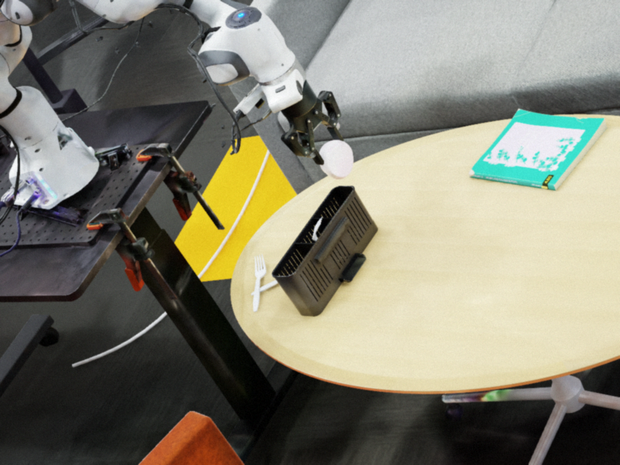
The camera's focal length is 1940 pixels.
Q: what is distance of the green notebook near (524,150) to the camera
[1] 3.88 metres
[2] 1.94 metres
A: [1] 3.88 metres
Q: What's the z-distance of the white fork near (255,301) from the camera?
[1] 3.94 metres
[2] 2.56 metres
A: [1] 3.94 metres
Q: What's the as-the-crow-flies distance from the black container near (330,243) to the white fork near (255,301)?
[1] 0.12 metres
[2] 0.23 metres
[3] 0.06 metres
A: [2] 0.23 metres
